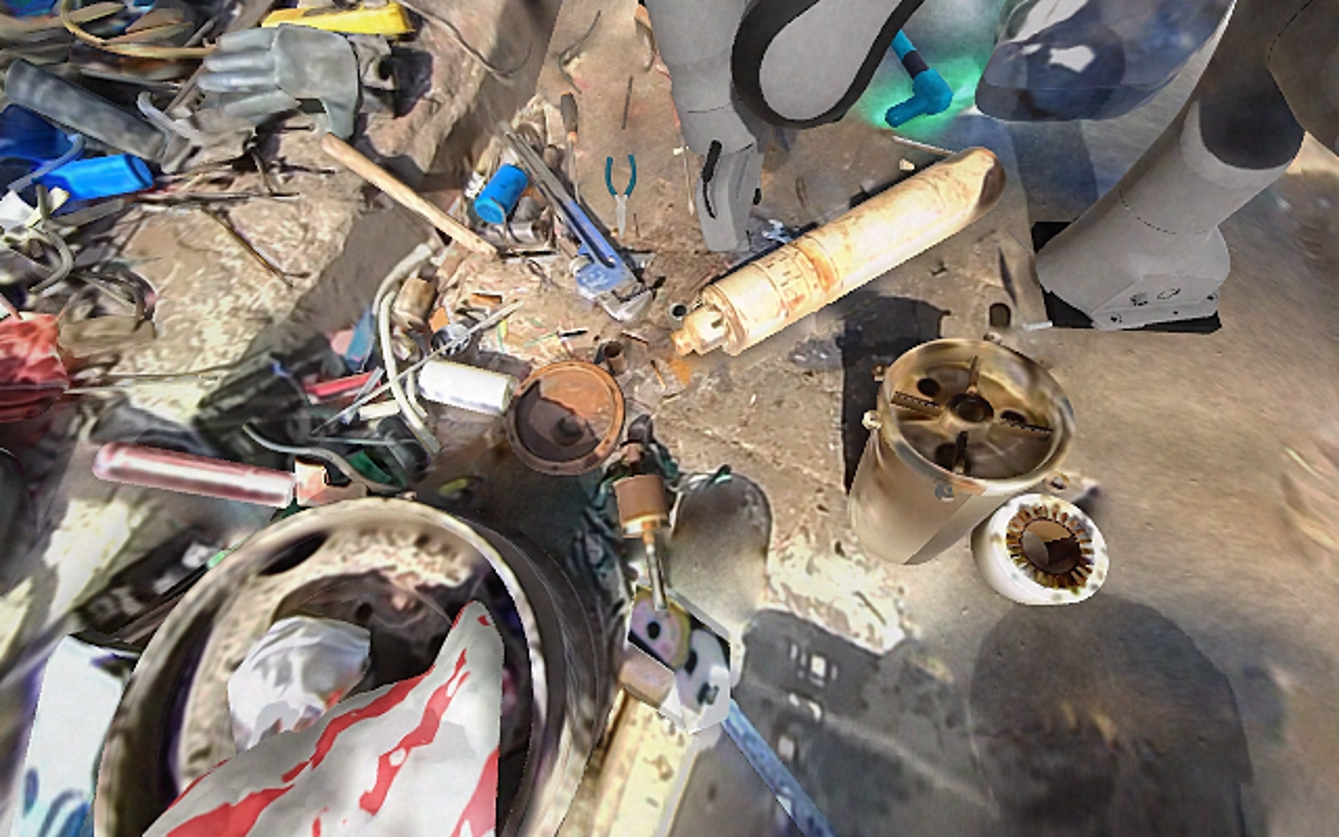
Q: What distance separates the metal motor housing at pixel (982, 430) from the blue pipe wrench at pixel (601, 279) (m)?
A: 0.546
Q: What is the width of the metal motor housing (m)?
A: 0.210
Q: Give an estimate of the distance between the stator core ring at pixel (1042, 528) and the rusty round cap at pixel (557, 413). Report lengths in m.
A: 0.607
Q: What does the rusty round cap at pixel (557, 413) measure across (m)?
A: 0.154
